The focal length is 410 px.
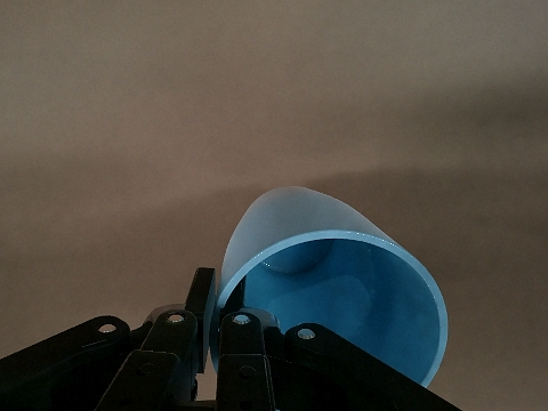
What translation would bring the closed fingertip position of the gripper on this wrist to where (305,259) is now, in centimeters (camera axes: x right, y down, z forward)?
(3.8, -0.5, 7.7)

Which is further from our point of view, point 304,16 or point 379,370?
point 304,16

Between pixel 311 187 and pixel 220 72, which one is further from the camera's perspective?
pixel 311 187

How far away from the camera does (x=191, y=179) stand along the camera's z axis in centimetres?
26.7

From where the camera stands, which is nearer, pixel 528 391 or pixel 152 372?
pixel 152 372

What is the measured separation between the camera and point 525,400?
331 millimetres

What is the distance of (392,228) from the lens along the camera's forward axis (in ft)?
0.943

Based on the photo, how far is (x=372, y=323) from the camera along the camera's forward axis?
183mm

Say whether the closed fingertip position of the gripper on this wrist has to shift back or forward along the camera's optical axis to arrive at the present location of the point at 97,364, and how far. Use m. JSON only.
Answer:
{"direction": "back", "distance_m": 0.056}

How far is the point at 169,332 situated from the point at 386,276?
10.4 centimetres

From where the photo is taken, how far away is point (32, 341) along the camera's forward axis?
28.7 centimetres

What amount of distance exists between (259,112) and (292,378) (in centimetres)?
18.4

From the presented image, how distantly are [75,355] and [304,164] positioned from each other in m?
0.196

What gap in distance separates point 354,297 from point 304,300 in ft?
0.095

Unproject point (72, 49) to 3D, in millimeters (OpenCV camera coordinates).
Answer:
(-123, -95, 242)

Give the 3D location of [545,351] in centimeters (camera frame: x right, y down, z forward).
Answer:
(19.8, 10.7, 32.1)

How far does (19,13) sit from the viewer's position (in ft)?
0.768

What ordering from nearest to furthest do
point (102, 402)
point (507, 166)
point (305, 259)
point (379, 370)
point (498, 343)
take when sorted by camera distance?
point (102, 402) < point (379, 370) < point (305, 259) < point (507, 166) < point (498, 343)

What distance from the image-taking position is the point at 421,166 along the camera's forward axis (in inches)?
10.96

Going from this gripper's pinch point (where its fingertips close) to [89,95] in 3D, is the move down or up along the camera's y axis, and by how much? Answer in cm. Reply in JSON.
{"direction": "up", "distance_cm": 10.5}

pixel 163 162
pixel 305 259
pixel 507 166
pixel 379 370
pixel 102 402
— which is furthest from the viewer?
pixel 507 166

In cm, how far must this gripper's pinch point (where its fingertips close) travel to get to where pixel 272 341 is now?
4.9

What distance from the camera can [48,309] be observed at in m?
0.282

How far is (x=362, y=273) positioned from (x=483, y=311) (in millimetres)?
156

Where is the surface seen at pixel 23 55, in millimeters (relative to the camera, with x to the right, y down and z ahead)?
(-153, -92, 240)

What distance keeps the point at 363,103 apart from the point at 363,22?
4.7cm

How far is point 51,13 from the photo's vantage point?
0.236m
